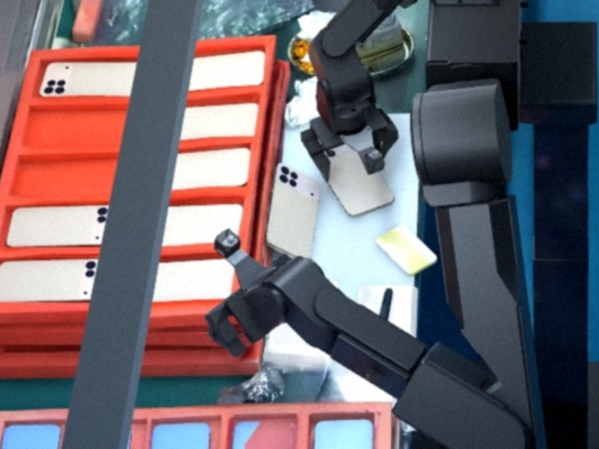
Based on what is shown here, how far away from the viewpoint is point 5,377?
3277 mm

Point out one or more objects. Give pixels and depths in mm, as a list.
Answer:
- blue phone (247, 430): 3125 mm
- red tray (283, 418): 3132 mm

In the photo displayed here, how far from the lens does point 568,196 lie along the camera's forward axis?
9.911 feet

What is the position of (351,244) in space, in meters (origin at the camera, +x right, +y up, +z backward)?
(0.077, -0.029, -3.399)

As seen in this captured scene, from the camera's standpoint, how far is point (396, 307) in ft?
10.830

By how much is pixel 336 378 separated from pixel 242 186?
31.2 cm

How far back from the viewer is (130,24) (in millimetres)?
3774

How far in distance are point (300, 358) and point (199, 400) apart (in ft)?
0.512

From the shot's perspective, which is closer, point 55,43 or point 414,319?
point 414,319

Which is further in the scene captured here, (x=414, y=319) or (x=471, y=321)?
(x=414, y=319)

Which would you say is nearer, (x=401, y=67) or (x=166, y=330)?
(x=166, y=330)

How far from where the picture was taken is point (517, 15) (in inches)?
111.36

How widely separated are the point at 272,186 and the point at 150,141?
119.7cm

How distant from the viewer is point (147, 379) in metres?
3.259

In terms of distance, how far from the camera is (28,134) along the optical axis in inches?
136.69

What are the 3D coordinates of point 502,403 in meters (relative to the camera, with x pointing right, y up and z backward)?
(0.245, -0.216, -2.762)

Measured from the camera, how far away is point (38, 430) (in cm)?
315.5

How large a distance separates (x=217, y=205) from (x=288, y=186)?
0.179 meters
